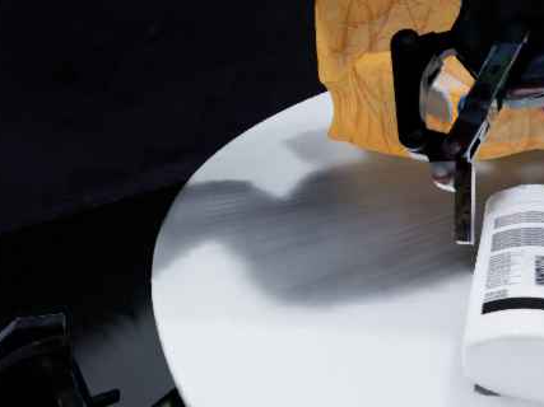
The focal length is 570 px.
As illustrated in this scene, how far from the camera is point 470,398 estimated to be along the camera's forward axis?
0.194 meters

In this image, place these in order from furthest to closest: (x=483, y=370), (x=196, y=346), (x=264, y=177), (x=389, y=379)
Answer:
1. (x=264, y=177)
2. (x=196, y=346)
3. (x=389, y=379)
4. (x=483, y=370)

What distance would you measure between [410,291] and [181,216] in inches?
7.55

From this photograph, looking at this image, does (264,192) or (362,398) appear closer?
(362,398)

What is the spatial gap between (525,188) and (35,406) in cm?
33.4

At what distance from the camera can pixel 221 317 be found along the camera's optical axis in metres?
0.271

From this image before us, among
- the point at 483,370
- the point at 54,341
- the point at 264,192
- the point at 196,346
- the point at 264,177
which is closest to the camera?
the point at 483,370

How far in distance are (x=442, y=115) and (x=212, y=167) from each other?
0.198 m

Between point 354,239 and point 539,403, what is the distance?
0.482 ft

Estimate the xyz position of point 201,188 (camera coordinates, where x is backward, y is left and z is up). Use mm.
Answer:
(-448, 55, 12)

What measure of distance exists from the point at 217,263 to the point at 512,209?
6.26 inches

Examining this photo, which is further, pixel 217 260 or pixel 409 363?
pixel 217 260

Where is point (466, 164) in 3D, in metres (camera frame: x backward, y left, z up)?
(-0.260, -0.090, 0.018)

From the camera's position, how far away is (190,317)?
0.276 meters

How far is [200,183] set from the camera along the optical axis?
0.460 meters

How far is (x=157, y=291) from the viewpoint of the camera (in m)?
0.305

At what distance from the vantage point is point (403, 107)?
0.894ft

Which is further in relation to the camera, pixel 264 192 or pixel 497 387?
pixel 264 192

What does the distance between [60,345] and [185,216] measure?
0.116 meters

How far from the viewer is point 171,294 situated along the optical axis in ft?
0.984

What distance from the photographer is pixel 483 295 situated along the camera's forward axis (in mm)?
205

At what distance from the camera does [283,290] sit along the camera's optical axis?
0.283 metres

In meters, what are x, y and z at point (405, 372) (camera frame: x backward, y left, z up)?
(-0.212, -0.050, -0.063)
